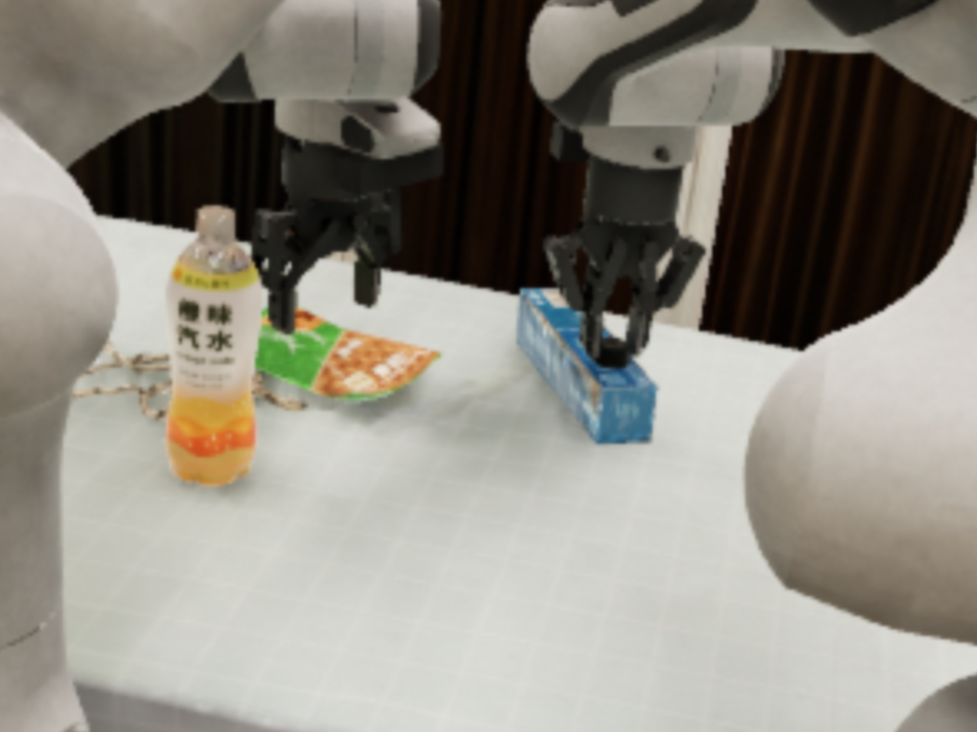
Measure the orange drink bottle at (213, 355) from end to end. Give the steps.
Physical size: about 20.7 cm
Endpoints: (213, 205), (213, 486)
Size in pixels = 486 - 205 = 281 px
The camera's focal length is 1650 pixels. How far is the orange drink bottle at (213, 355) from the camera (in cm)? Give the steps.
Distance from the camera = focal length * physical size / size in pixels = 1650 * 20.7 / 281 = 121.5 cm
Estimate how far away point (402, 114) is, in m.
1.263
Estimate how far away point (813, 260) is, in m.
1.822
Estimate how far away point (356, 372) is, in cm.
134.6
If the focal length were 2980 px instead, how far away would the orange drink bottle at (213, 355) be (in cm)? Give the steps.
Distance from the camera = focal length * physical size / size in pixels = 2980 * 20.7 / 281 = 219.5 cm
